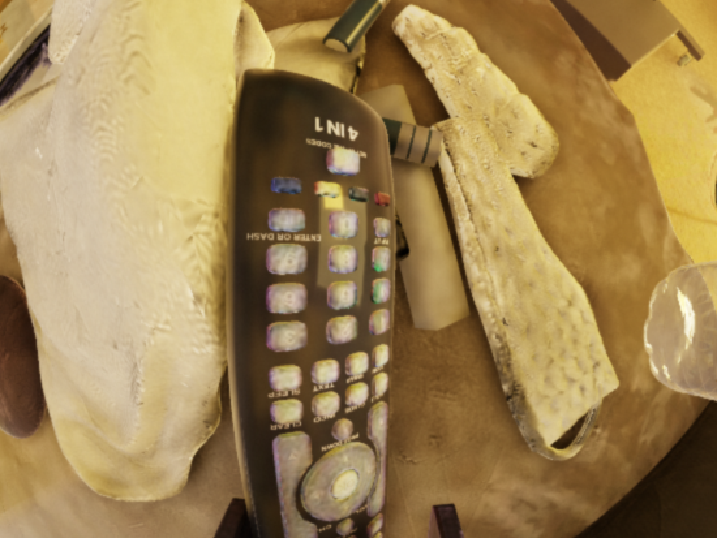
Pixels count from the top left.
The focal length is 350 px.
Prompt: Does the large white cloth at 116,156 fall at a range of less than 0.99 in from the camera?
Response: nope

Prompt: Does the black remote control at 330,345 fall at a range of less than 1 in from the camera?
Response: nope

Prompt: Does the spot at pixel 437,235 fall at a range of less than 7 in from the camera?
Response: yep

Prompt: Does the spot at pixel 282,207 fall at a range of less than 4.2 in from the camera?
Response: yep

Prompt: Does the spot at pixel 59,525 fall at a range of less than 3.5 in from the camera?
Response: nope

